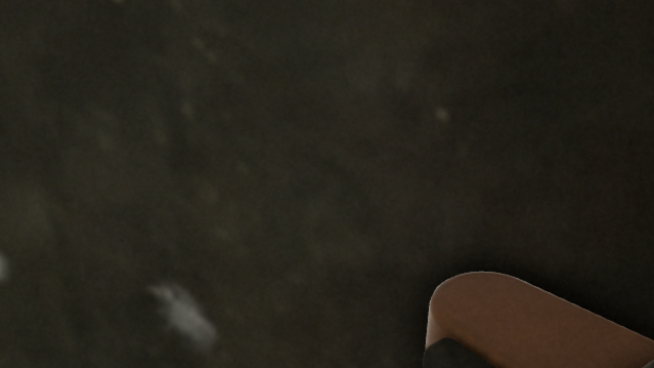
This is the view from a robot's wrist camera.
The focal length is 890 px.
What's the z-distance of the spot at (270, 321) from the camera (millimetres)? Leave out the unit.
136

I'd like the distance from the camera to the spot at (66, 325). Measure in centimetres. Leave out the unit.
14.5

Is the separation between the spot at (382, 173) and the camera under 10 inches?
Yes.

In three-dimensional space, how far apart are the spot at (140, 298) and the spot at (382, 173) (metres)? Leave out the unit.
0.045

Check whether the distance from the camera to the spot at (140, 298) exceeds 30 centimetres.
No.

